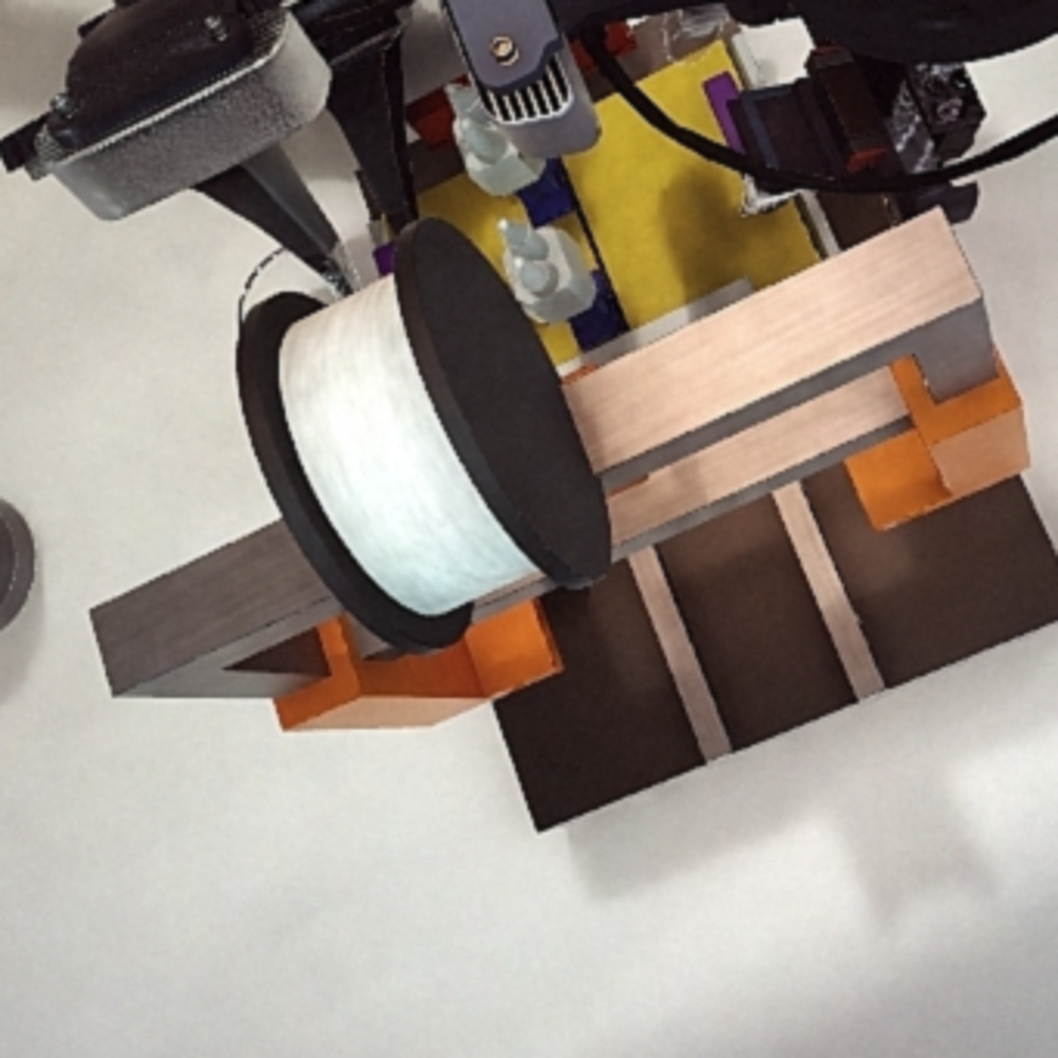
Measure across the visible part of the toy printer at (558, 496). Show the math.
True size ≈ 19.6 cm
Opposite edges: (105, 678), (989, 324)
Apparent size = √((989 - 105)² + (678 - 324)²) = 952 px
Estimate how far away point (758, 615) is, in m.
0.469
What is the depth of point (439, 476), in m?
0.222
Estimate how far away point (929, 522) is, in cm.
45.8
